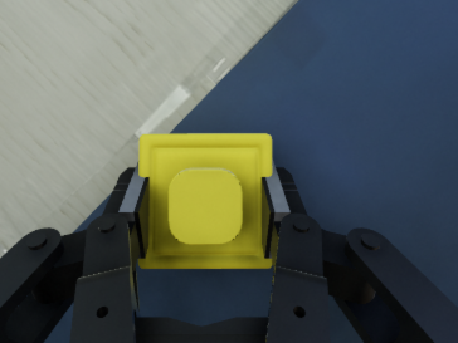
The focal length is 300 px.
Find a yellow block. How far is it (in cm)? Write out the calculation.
Position in the image: (204, 219)
Edges: (205, 133), (205, 268)
Apparent size = 268 - 133 = 135 px
Real size: about 5.1 cm
Distance = focal length * real size / apparent size = 300 * 5.1 / 135 = 11.3 cm
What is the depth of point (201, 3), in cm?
17.7
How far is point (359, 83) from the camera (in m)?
0.18
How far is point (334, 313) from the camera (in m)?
0.17
